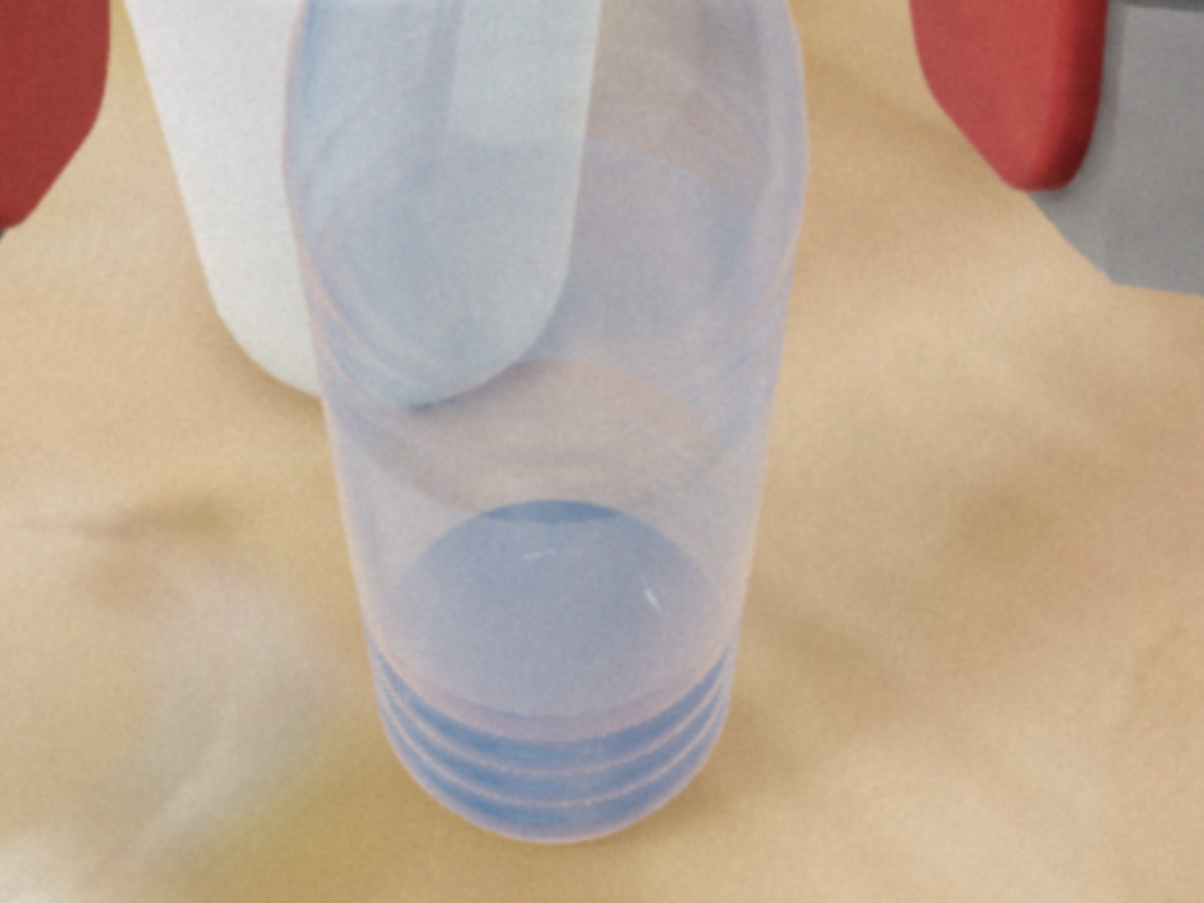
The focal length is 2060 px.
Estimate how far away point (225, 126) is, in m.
0.318
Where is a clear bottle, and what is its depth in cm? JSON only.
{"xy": [628, 288], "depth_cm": 20.8}
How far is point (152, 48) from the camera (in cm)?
31.8
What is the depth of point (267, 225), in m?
0.337
